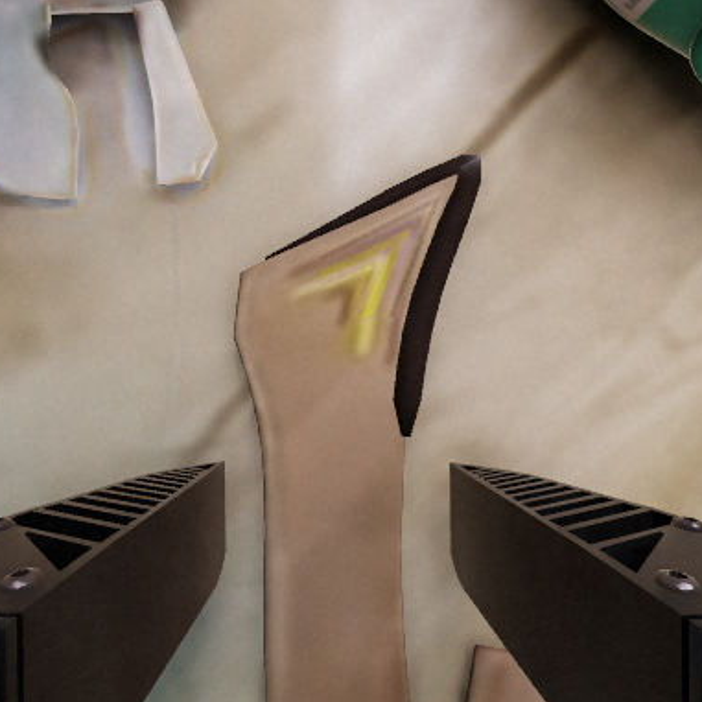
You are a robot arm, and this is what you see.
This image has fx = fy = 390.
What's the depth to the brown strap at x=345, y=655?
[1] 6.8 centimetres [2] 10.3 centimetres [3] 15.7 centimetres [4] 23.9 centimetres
[2]
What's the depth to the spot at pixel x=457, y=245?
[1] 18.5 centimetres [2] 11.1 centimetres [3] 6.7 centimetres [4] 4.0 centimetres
[2]
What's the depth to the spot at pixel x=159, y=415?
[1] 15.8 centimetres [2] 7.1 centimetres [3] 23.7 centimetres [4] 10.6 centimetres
[4]
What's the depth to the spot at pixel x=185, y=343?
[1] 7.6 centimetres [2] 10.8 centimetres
[2]
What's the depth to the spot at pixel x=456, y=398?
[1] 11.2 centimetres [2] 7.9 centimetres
[1]
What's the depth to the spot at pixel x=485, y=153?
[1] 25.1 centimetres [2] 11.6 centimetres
[2]
